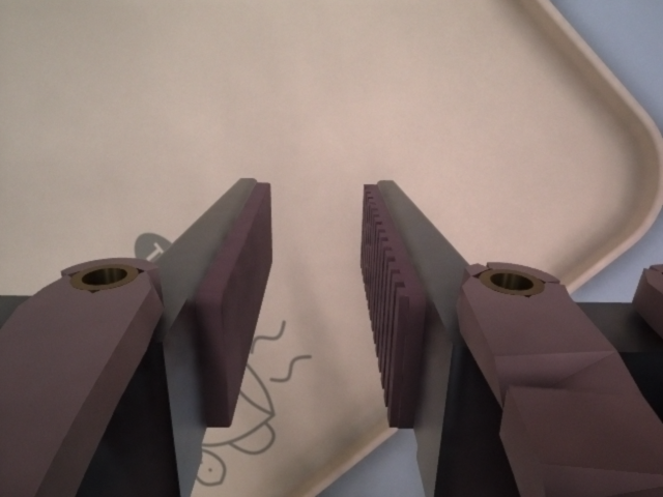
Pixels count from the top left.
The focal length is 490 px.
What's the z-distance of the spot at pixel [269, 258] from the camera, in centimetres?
10.9 centimetres
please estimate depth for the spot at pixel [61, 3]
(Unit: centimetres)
20.8 centimetres
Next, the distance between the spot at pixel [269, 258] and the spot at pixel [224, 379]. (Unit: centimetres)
5.1 centimetres
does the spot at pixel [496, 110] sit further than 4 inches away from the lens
yes
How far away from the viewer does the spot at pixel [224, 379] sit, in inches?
2.4 inches
